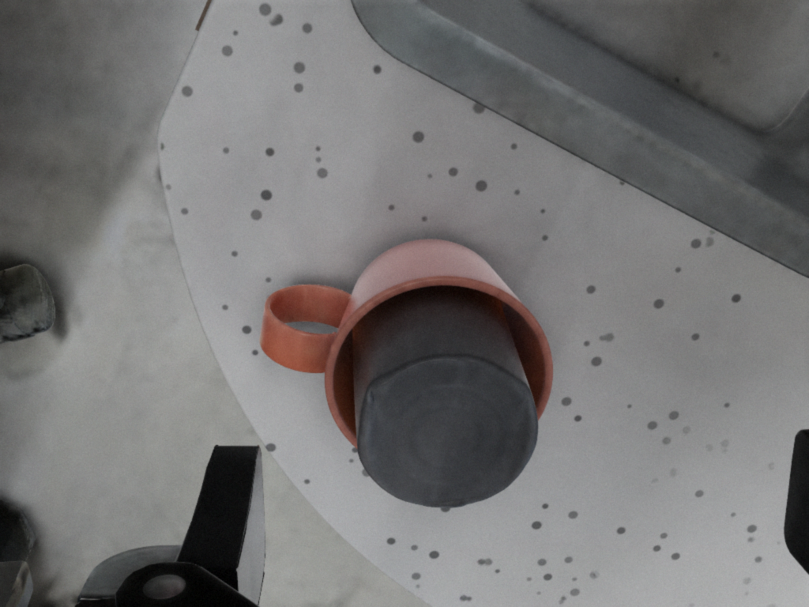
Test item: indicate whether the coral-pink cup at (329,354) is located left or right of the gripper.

left

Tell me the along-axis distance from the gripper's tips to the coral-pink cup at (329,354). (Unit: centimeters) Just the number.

7.4

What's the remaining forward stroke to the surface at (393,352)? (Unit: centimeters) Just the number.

5.9

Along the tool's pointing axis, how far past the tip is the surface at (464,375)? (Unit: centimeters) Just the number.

5.0

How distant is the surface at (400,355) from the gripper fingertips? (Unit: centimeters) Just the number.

5.8

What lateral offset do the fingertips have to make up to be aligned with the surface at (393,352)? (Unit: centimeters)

left 1.9

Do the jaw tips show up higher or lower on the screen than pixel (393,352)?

lower

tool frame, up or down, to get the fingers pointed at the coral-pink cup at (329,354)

down

